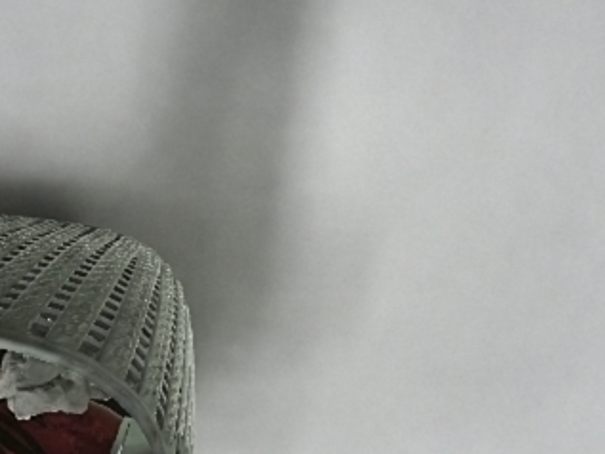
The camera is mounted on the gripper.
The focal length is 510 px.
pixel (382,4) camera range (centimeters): 20.1
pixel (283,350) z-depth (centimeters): 25.0
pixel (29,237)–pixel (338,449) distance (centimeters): 21.2
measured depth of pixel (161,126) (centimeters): 21.2
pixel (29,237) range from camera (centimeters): 14.2
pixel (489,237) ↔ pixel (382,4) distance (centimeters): 11.6
